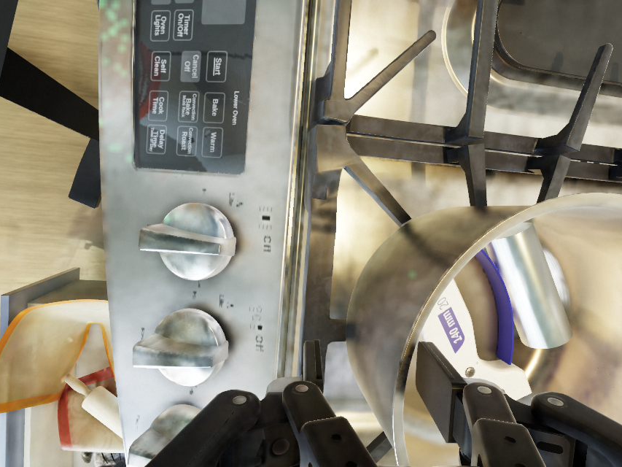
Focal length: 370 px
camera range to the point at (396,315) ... 0.165 m
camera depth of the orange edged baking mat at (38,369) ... 0.805 m
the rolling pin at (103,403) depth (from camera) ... 0.878 m
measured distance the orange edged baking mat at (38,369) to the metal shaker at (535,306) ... 0.962 m
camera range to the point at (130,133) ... 0.259 m
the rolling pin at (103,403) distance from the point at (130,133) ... 0.858 m
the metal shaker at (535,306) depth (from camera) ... 0.232 m
